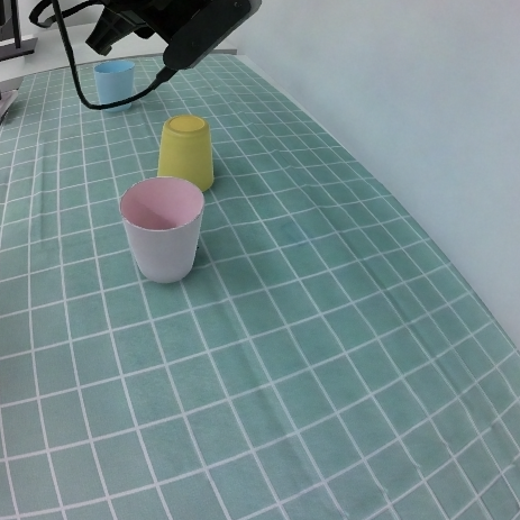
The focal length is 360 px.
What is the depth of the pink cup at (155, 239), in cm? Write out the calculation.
Physical span ≈ 9.9 cm
Opposite edges: (148, 278), (167, 176)
Span in pixels = √((167 − 148)² + (278 − 176)²) = 104 px
Depth = focal length × physical span ÷ span in pixels = 360 × 9.9 ÷ 104 = 34.3 cm
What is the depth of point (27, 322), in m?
0.288
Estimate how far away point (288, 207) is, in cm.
45.5
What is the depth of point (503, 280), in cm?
35.8
